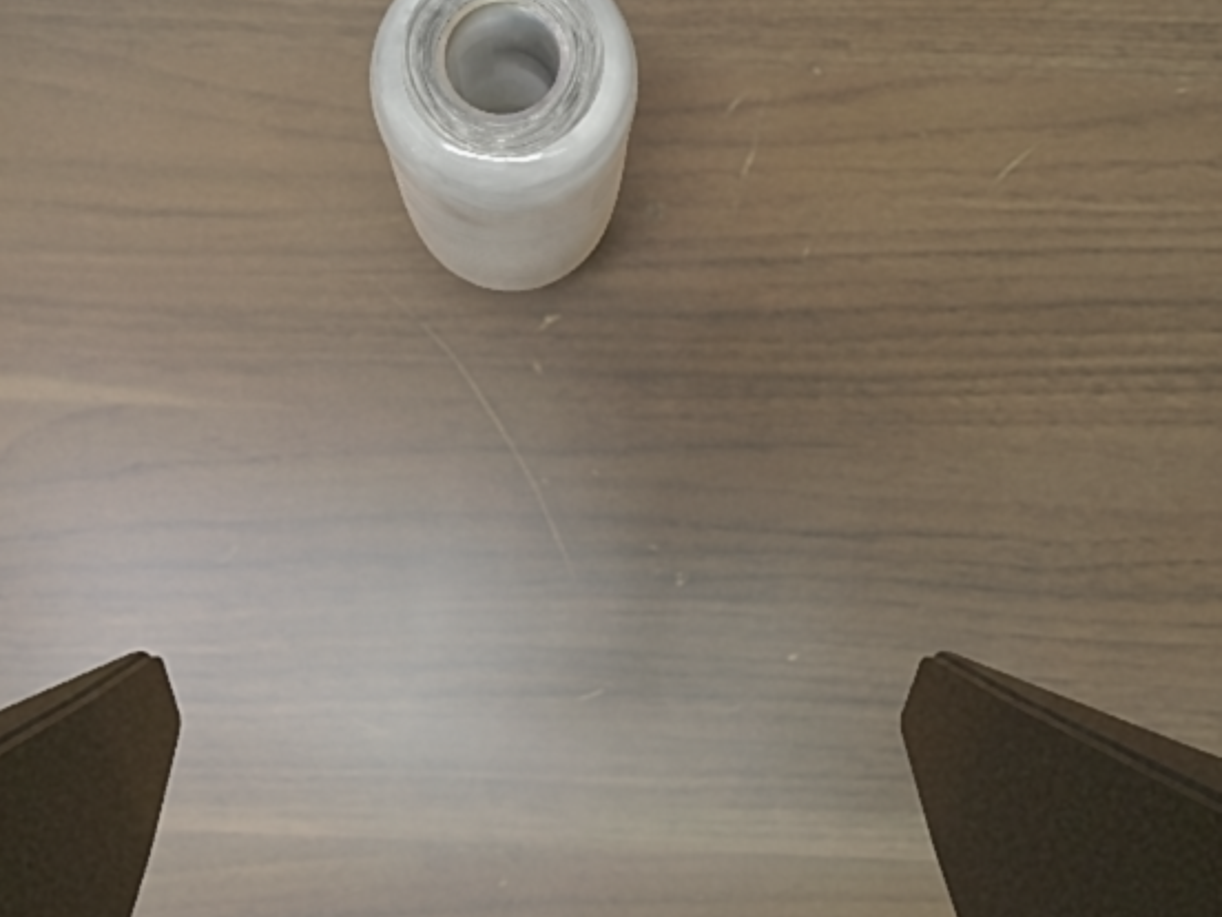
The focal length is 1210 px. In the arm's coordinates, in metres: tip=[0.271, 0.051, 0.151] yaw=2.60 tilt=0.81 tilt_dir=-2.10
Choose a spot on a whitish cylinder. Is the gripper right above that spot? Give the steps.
Whitish cylinder: pixel (452, 67)
Where the gripper would land: (536, 573)
Error right in the picture ≈ -0.015 m
Error up in the picture ≈ 0.099 m
Picture right, in the arm's axes = (cos(yaw), sin(yaw)) = (cos(2.60), sin(2.60)) = (-0.857, 0.516)
Picture up, in the arm's axes = (-sin(yaw), cos(yaw)) = (-0.516, -0.857)
Move = error right * picture right + error up * picture up = -0.015 * (-0.857, 0.516) + 0.099 * (-0.516, -0.857) = (-0.038, -0.093) m
Goal = tip + move = (0.271, 0.051) + (-0.038, -0.093) = (0.233, -0.042) m
Distance to move = sqrt((-0.038)^2 + (-0.093)^2) = 0.100 m
Lined up (within 0.02 m)? 0.100 >= 0.02, so no
